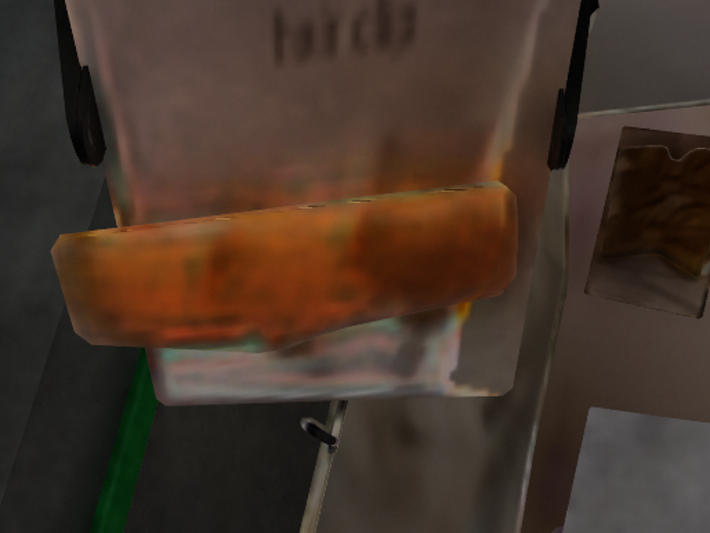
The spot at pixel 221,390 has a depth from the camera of 129 millimetres.
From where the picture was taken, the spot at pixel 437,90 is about 98 millimetres away.
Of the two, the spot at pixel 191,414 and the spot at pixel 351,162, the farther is the spot at pixel 191,414.
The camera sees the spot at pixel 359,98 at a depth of 99 millimetres.
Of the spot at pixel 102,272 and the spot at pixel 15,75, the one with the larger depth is the spot at pixel 15,75.
